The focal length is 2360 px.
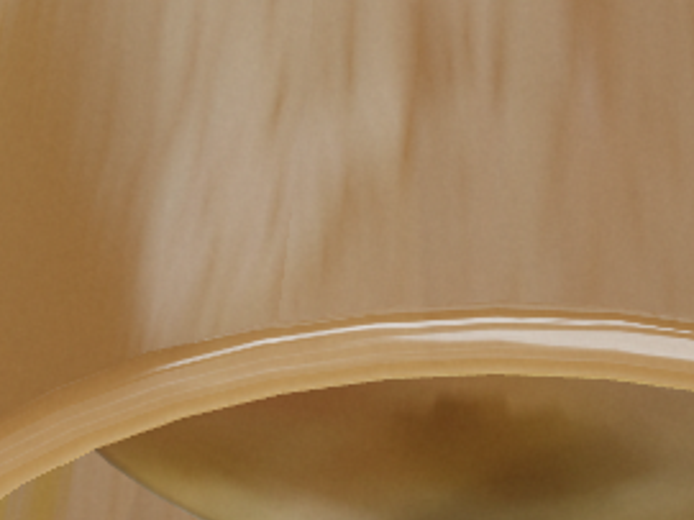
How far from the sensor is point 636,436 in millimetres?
170

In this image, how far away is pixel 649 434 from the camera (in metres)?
0.170

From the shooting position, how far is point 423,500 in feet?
0.575

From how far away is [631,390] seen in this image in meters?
0.167

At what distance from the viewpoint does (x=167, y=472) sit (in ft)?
0.570

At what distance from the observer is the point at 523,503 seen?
0.175m

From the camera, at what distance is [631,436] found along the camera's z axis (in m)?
0.170

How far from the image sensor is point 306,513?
0.579ft
